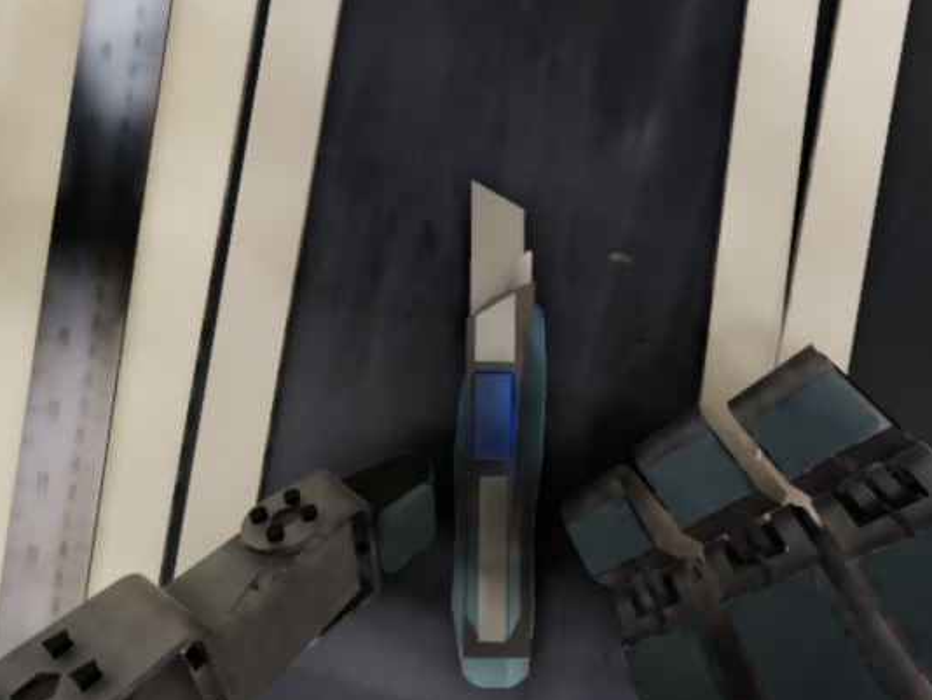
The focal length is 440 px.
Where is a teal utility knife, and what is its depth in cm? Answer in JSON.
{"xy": [491, 603], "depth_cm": 14.6}
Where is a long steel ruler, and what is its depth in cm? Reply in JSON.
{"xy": [84, 372], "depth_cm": 15.5}
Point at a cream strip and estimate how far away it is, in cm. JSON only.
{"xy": [288, 123], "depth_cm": 15.8}
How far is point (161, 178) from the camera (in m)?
0.158
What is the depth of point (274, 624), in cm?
9.7
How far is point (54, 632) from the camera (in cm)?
7.7
